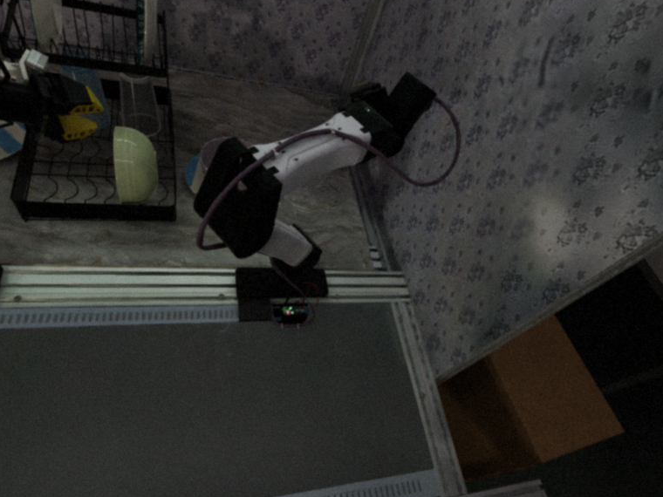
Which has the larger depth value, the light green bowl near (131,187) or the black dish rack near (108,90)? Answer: black dish rack
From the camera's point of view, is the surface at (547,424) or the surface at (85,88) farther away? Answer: surface at (547,424)
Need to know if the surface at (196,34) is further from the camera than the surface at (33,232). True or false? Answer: true
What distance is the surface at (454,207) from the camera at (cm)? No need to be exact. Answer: 80
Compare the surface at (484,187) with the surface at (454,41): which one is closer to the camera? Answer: surface at (484,187)
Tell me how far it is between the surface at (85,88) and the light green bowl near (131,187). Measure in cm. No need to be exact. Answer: 18
